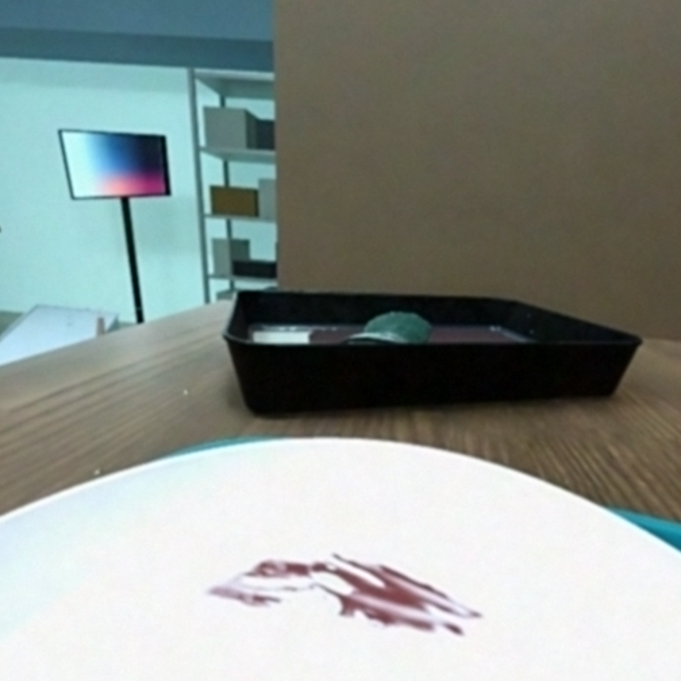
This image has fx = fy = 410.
1. For pixel (368, 301) and the black tray at (564, 356), whose distance to the camera is larger? Use a full sentence.
In terms of distance to the camera, between pixel (368, 301) and the black tray at (564, 356) the larger belongs to pixel (368, 301).
2. Pixel (262, 303) or pixel (507, 353): which one is nearer the camera? Use a full sentence.
In the comparison between pixel (262, 303) and pixel (507, 353), the closer to the camera is pixel (507, 353).
3. depth of pixel (546, 218)
Use a full sentence.
Judging by eye, pixel (546, 218) is 18.3 in from the camera.
4. Looking from the camera, how much further away is pixel (570, 183) than pixel (135, 511)? Use a full sentence.
The depth gap between pixel (135, 511) and the farther pixel (570, 183) is 13.1 in.
5. Compute the depth of pixel (416, 624) in camera coordinates. Use a full sentence.
From the viewpoint of this photo, pixel (416, 624) is 3.5 in away.
6. Any idea how far the black tray at (564, 356) is from pixel (546, 218)? Use a full sentence.
Between the black tray at (564, 356) and pixel (546, 218), the distance is 11.3 in.
7. How far do you reckon pixel (262, 303) is from pixel (368, 301)? Use a full sentence.
In the real scene, pixel (262, 303) and pixel (368, 301) are separated by 3.7 in, point to point.
